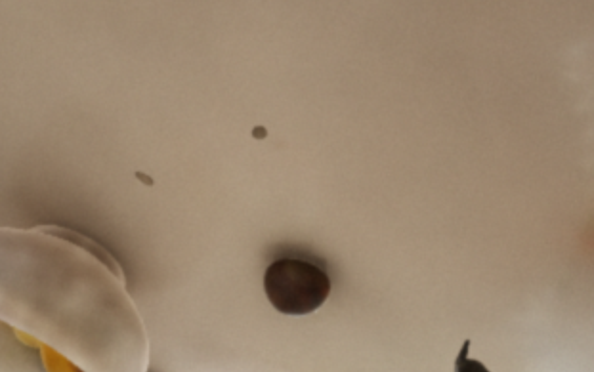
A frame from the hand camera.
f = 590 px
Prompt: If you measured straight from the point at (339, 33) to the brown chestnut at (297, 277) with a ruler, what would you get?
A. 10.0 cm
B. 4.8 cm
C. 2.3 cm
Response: A

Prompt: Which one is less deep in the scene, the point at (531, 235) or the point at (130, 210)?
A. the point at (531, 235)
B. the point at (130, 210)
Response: A

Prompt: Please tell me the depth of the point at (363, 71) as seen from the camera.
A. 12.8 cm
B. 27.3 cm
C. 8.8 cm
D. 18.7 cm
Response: D

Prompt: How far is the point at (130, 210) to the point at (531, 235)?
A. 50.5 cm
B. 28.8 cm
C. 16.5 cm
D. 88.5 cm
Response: C

